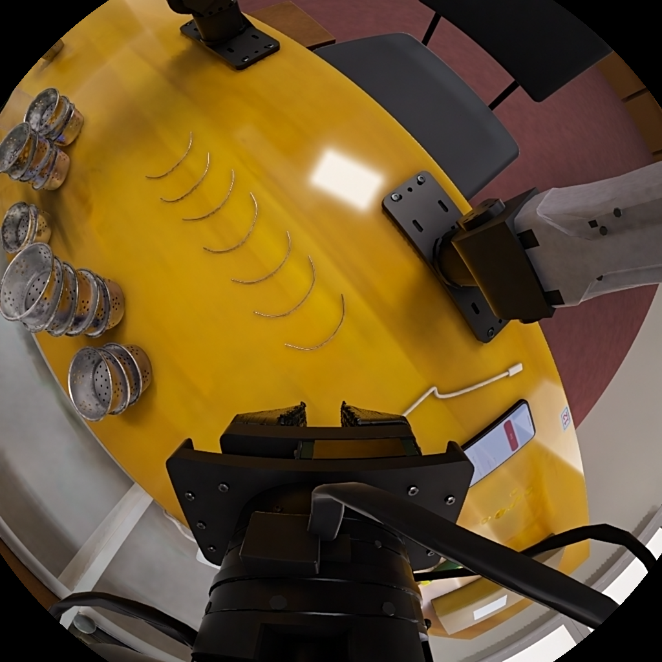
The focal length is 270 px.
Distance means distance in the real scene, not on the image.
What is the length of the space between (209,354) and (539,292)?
30.0cm

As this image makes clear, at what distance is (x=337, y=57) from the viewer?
0.47 metres

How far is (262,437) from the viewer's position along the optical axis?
0.289ft

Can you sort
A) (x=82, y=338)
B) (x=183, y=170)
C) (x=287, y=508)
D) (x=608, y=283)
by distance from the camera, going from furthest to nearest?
(x=82, y=338)
(x=183, y=170)
(x=608, y=283)
(x=287, y=508)

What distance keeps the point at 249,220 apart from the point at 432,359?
248mm

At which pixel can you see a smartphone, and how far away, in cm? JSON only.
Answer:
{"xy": [487, 454], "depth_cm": 30.5}

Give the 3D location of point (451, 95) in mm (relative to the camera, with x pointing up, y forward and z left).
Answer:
(643, 503, -329)

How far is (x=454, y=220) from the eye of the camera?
259 mm

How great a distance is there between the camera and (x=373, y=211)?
0.27m

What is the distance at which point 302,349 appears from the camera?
28.1 cm

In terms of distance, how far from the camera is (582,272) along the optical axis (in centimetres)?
9.7

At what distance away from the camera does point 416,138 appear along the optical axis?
1.718 feet

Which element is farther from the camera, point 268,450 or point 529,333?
point 529,333

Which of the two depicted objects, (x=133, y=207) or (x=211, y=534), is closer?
(x=211, y=534)

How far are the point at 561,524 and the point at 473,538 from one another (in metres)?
0.79

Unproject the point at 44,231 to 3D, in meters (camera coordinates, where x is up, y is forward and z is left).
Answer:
(0.153, 0.234, 0.439)

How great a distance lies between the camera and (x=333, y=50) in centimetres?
46.9

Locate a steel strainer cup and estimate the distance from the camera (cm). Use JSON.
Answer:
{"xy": [100, 392], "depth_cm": 22.3}

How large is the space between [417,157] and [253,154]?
182 mm
